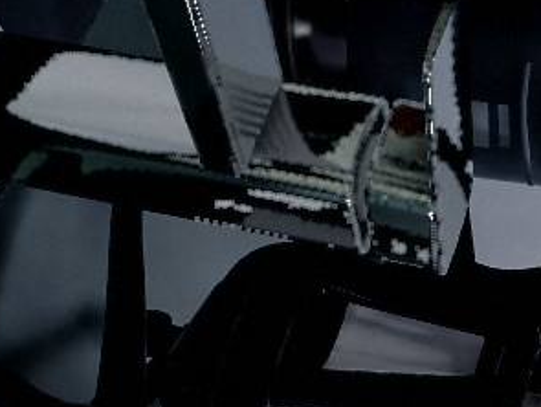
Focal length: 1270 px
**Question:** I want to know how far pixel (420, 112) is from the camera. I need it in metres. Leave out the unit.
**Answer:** 0.387

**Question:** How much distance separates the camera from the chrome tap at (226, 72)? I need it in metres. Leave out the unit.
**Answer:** 0.357

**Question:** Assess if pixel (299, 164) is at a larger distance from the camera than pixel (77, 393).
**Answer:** no

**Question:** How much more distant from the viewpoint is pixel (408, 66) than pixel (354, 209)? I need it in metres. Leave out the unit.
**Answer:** 1.673

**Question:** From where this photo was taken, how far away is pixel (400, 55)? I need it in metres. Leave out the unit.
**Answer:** 2.045

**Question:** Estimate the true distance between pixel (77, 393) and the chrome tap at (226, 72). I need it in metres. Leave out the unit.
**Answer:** 1.517

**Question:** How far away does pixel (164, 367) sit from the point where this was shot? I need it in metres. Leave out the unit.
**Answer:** 1.379

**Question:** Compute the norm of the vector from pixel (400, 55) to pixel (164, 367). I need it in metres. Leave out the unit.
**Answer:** 0.848

